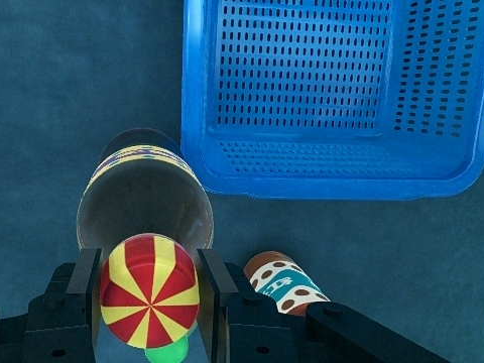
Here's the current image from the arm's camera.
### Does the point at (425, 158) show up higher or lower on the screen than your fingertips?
In the image, the point at (425, 158) appears higher than the fingertips.

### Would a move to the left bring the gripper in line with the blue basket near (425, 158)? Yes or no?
no

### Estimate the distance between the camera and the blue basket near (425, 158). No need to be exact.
I'd say 45 cm.

